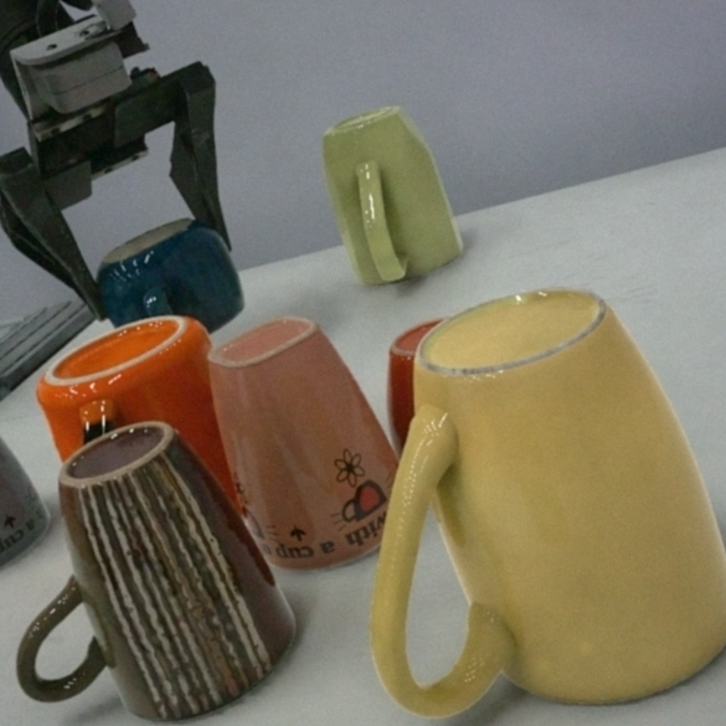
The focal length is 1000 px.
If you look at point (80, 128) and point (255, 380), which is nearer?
point (255, 380)

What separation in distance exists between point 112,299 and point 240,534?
29.7cm

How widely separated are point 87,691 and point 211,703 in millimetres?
65

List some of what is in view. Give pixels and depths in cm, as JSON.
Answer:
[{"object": "brown mug", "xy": [132, 521], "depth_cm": 31.9}, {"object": "light green mug", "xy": [395, 164], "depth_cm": 68.7}, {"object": "yellow mug", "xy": [627, 577], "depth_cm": 27.0}, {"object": "pink mug", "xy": [307, 480], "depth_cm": 38.4}]

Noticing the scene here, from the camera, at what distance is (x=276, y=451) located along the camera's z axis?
1.251ft

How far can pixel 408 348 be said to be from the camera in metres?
0.438

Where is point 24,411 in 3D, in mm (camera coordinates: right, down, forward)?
(-246, 35, 722)

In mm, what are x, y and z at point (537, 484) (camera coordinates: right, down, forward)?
(46, 32, 264)

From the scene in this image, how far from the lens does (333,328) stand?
0.672m

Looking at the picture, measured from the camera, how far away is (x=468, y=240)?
763 mm

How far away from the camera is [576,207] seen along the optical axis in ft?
2.461

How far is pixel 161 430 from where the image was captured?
34.4cm

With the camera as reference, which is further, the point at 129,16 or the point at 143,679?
the point at 129,16

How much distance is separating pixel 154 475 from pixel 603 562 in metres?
0.144

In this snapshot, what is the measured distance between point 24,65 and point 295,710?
1.230 feet

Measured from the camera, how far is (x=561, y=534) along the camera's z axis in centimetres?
26.6

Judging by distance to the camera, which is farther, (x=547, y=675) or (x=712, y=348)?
(x=712, y=348)

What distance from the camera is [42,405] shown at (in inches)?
17.45
